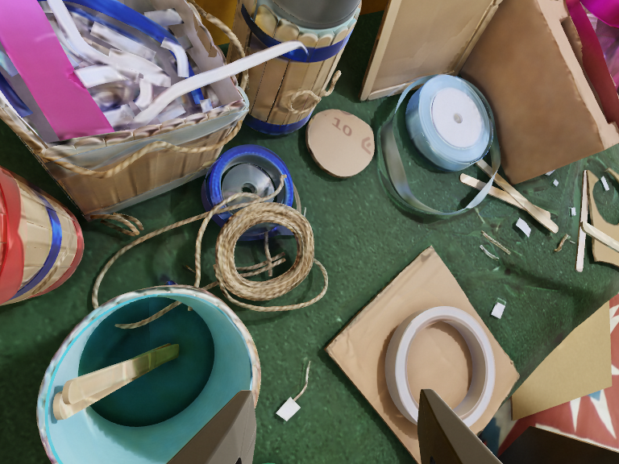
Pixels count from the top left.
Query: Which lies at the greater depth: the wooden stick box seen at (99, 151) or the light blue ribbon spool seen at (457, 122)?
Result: the light blue ribbon spool
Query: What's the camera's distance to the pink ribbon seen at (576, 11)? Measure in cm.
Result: 32.8 cm
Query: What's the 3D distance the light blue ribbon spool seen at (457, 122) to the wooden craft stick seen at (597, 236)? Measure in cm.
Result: 15.8 cm
